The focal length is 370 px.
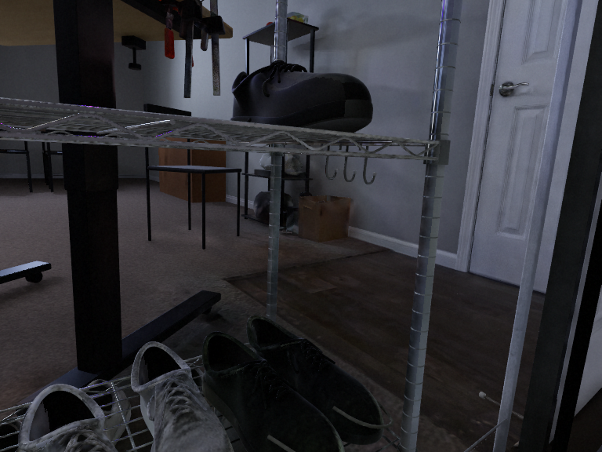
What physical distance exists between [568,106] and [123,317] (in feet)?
6.231

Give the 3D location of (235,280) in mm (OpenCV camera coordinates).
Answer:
(-293, 244, 1651)

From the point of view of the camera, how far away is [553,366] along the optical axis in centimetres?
65.3

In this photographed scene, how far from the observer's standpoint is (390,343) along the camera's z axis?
3.778 ft

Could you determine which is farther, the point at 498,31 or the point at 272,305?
the point at 498,31

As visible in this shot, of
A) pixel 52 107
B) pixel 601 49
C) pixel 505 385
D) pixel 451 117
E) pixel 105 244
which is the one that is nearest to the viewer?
pixel 52 107

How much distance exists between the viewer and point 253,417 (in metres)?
0.502

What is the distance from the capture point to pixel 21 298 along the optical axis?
133.9cm

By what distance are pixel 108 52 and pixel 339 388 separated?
75.9 centimetres

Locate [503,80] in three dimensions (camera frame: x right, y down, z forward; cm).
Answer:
(94.5, -67.8, 172.2)

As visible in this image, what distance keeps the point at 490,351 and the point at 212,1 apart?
1241 millimetres

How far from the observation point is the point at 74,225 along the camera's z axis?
74.7 cm

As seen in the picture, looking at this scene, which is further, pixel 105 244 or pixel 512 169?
pixel 512 169

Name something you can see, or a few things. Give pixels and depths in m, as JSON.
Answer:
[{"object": "mottled trainer", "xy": [169, 380], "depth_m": 0.501}, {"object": "black chair", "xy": [194, 169], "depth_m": 2.052}, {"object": "dark trainer", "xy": [279, 408], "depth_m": 0.502}, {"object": "wire shelf rack", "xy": [141, 120], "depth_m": 0.310}]

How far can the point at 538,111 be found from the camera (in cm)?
161.9

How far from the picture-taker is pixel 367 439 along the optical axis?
0.523 meters

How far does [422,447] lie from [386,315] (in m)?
0.636

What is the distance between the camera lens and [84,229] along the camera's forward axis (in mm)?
741
